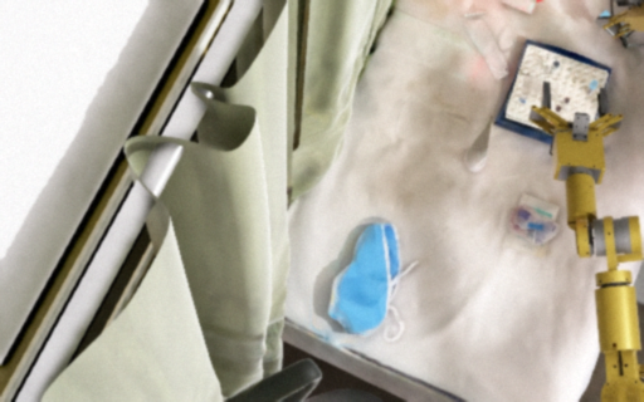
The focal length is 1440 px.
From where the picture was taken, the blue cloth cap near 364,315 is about 2.66 meters away.
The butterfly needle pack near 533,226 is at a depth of 2.75 meters.
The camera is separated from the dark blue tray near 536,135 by 2.80 meters.
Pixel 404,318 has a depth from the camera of 2.70 meters.
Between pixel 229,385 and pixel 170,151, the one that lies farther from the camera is pixel 229,385.
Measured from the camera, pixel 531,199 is 2.77 meters away.
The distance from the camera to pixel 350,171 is 2.78 meters.
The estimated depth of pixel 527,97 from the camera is 2.81 meters.
